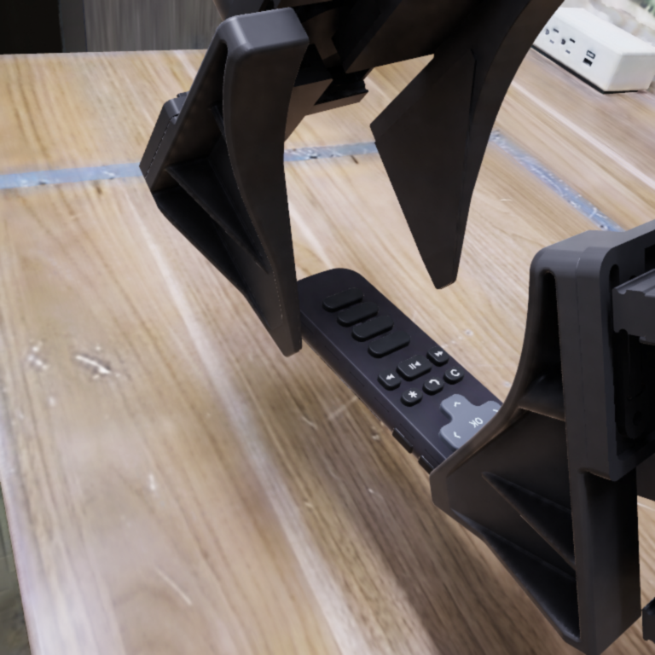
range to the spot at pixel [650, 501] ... 36.0 centimeters.
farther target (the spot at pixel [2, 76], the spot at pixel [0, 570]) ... The spot at pixel [0, 570].
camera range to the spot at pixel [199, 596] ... 28.7 centimeters.
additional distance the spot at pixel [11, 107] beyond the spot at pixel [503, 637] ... 26.9 centimeters.
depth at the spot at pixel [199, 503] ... 31.9 centimeters.
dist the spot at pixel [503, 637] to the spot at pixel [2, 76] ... 58.2 centimeters.
